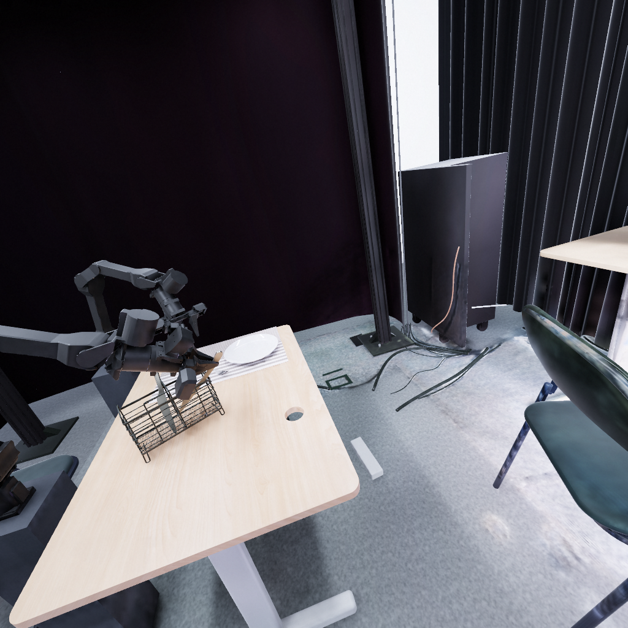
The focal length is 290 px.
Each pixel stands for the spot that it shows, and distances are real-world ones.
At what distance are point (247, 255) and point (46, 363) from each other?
4.825 ft

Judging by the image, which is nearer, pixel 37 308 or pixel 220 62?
pixel 220 62

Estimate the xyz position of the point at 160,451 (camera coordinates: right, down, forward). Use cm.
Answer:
(-38.0, 34.0, 71.2)

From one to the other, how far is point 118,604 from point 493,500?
1.204 meters

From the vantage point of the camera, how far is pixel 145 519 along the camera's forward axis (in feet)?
1.834

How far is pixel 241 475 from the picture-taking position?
23.95 inches

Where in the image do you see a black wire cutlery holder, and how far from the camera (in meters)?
(135,438), 0.706 meters

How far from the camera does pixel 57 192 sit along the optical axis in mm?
1636

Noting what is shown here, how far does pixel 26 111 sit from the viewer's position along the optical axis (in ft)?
4.824

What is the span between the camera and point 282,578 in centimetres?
93.7

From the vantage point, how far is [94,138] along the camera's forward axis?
1540 millimetres

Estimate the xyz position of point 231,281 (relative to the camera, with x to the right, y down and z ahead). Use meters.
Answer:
(-0.544, -0.216, 1.900)

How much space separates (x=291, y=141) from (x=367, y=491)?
1797mm

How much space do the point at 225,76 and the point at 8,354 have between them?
2.058 m

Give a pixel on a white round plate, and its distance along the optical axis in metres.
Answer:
[259,348], 1.085 metres

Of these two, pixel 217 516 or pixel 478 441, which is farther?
pixel 478 441

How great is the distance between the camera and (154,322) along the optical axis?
1.909ft

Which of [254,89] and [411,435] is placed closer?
[411,435]

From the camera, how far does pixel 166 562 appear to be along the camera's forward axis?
482 millimetres
